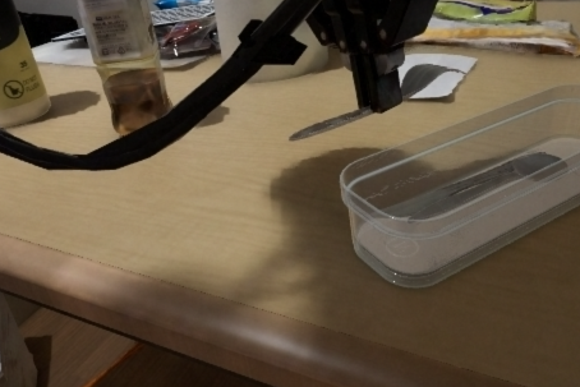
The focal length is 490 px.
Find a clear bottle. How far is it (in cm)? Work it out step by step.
Pixel: (123, 60)
Edges: (86, 37), (151, 17)
Size in the image = √((151 − 86)² + (37 − 17)²) = 68 px
Physical size ≈ 6.7 cm
Distance = focal length × physical size / size in the image = 490 × 6.7 / 68 = 48.3 cm
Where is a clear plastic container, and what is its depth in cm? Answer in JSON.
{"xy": [571, 121], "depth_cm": 41.3}
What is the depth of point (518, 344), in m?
0.250
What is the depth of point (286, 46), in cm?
14.0
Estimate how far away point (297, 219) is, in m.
0.363
